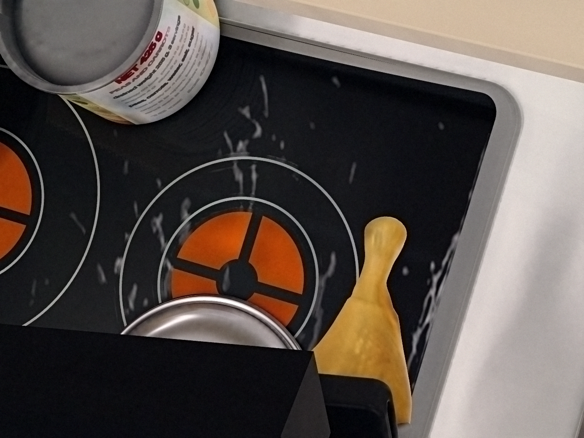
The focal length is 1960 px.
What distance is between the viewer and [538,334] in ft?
2.166

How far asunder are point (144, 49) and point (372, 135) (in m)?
0.087

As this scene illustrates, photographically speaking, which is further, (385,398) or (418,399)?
(418,399)

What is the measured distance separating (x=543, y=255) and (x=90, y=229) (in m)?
0.170

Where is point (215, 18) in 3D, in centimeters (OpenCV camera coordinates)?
(-2.8, -7.3, 71.4)

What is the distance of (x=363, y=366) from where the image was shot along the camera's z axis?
0.580 meters

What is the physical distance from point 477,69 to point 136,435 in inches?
12.02

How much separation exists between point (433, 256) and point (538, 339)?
4.6cm

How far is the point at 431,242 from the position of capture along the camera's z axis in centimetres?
67.4

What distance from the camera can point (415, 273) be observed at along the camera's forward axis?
0.675 metres

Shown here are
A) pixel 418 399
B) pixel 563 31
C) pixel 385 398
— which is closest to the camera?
pixel 563 31

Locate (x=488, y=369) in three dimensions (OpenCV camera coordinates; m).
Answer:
(0.067, 0.051, 0.664)

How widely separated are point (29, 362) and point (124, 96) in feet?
0.880

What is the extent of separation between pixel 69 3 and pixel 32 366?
28.3 cm

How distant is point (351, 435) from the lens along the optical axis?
0.477 m

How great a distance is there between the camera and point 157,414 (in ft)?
1.343

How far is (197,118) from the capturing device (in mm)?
713

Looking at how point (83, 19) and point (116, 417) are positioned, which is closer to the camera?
point (116, 417)

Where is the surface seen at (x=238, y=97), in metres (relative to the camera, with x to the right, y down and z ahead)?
(-0.019, -0.044, 0.709)

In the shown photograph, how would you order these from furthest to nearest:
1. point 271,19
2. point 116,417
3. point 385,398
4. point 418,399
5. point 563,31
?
point 271,19, point 418,399, point 385,398, point 116,417, point 563,31

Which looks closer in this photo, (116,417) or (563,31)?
(563,31)

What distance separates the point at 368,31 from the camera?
24.0 centimetres

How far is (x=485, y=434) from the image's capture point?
0.661 metres
